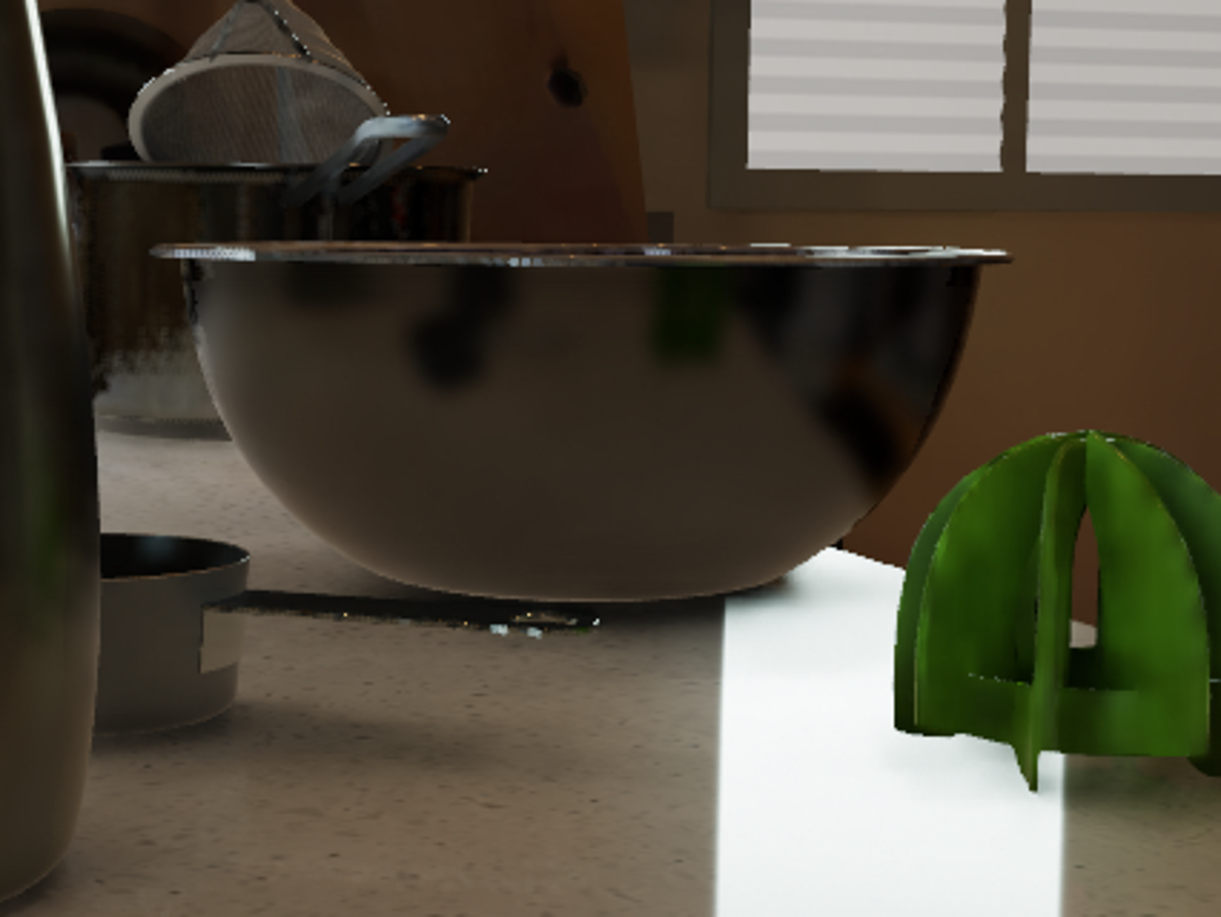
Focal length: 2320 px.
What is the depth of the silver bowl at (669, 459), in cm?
50.4
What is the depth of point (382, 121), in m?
0.742
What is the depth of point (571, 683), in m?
0.426
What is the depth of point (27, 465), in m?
0.275
